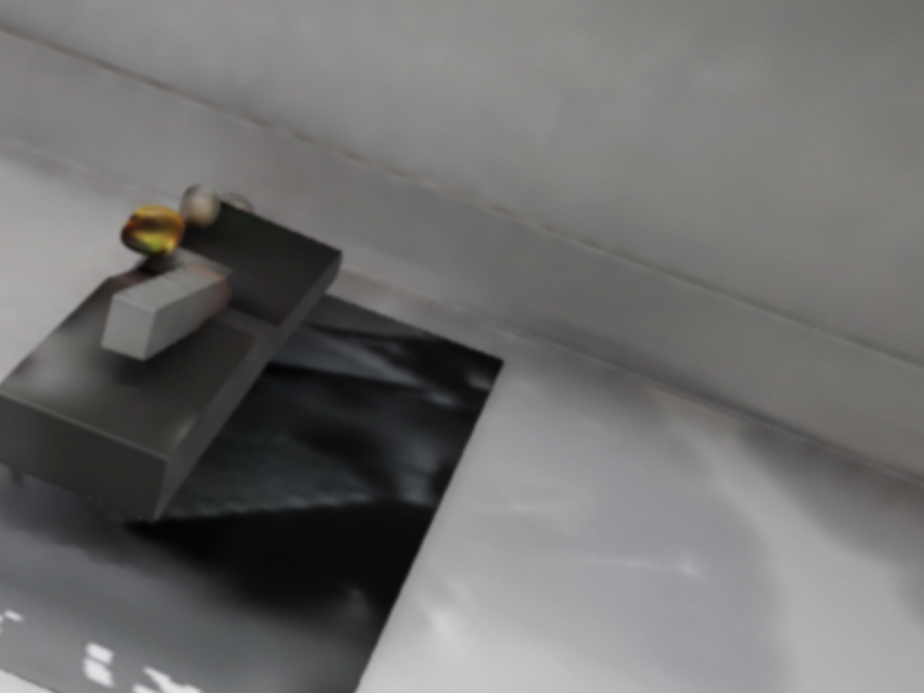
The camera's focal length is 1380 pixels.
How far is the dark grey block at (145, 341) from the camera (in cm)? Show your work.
Real span: about 12.4 cm
Endpoints: (86, 297), (235, 408)
Apparent span = sqrt((235 - 86)^2 + (408 - 297)^2) = 186 px
Distance = focal length * real span / apparent span = 1380 * 12.4 / 186 = 92.0 cm
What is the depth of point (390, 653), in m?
0.905
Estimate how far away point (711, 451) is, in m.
1.135
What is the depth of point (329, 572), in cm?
94.4
